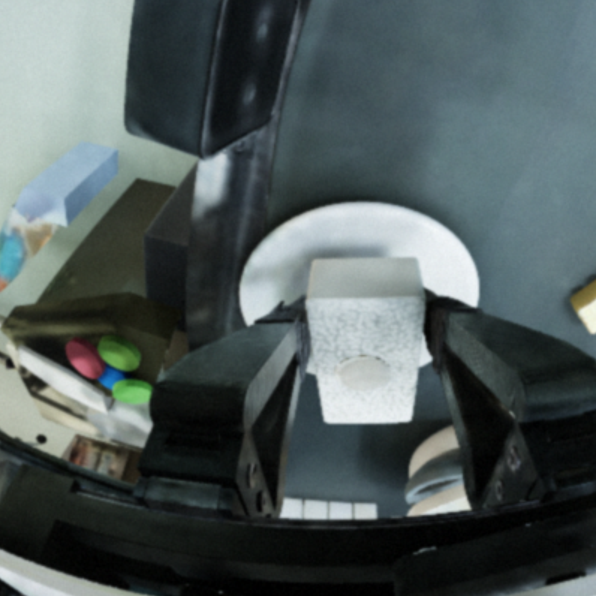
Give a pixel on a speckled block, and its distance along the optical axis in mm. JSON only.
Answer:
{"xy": [376, 334], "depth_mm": 130}

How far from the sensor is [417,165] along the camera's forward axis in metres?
0.13

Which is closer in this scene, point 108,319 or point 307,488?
point 307,488

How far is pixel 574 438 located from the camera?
0.210 feet

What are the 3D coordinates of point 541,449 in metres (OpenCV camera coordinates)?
(0.043, 0.030, 0.063)

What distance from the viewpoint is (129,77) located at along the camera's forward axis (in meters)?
0.09

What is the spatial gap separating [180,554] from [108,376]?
17.95 inches

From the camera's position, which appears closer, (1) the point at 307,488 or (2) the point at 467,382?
(2) the point at 467,382

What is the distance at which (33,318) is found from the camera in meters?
0.45

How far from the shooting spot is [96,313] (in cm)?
41.9

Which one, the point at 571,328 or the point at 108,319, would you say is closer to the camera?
the point at 571,328

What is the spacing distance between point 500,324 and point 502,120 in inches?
2.80

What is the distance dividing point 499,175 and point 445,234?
30 mm

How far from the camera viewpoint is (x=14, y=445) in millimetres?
379

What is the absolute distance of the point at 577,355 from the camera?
73 millimetres

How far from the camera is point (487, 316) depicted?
0.356 ft

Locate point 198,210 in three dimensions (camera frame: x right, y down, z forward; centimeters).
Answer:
(-4.0, -3.3, 15.7)

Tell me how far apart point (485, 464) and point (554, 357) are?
0.131 feet
